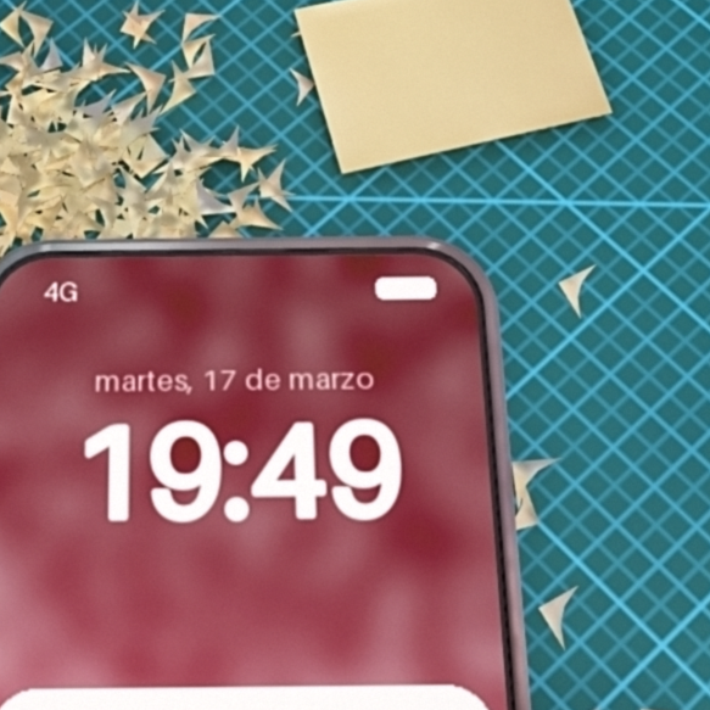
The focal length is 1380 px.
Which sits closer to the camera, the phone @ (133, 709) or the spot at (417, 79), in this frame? The phone @ (133, 709)
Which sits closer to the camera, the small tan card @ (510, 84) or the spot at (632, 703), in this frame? The spot at (632, 703)
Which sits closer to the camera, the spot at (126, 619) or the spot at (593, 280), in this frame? The spot at (126, 619)
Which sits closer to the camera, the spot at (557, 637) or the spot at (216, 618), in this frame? The spot at (216, 618)
